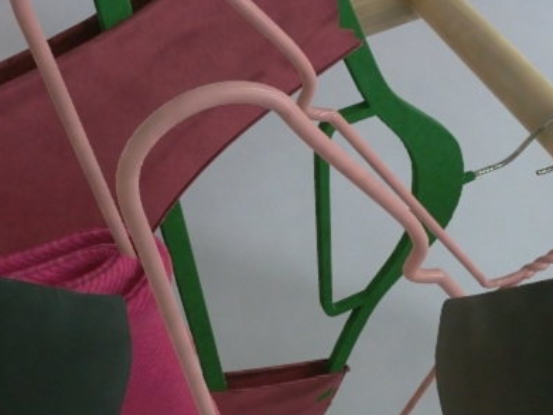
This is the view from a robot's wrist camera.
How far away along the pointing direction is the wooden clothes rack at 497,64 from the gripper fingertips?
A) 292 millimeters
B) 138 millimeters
A
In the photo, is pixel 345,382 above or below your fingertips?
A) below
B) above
A
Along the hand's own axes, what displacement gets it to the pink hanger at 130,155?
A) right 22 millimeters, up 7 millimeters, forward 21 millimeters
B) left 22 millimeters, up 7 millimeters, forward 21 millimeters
B
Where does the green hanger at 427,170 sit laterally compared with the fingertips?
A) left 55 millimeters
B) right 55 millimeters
B
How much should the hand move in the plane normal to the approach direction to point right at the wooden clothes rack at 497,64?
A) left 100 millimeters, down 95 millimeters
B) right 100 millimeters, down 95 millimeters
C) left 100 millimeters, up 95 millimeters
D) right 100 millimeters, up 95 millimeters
B
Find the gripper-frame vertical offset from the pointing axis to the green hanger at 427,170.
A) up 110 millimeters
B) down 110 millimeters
B
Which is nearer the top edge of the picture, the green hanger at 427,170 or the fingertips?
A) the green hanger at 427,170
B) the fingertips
A
